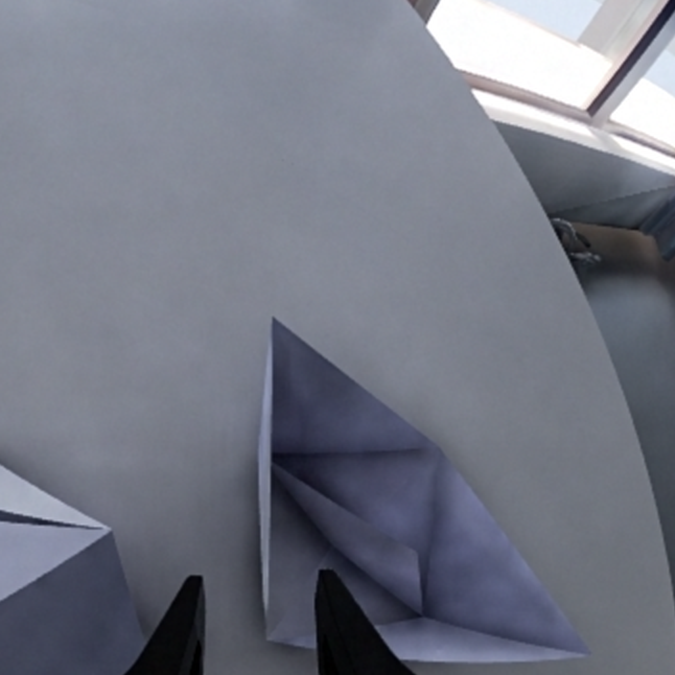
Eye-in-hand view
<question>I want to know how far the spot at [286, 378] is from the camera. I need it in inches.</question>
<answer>6.2 inches.</answer>
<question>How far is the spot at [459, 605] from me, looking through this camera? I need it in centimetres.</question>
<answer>The spot at [459, 605] sits about 17.4 centimetres away.</answer>
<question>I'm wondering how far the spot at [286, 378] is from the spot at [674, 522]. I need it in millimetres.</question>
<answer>Roughly 1792 millimetres.</answer>
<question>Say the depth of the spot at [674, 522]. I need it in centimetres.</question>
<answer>About 133.0 centimetres.</answer>
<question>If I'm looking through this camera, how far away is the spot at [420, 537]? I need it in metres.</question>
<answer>The depth is 0.194 metres.</answer>
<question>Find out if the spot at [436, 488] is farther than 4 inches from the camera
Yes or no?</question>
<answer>yes</answer>
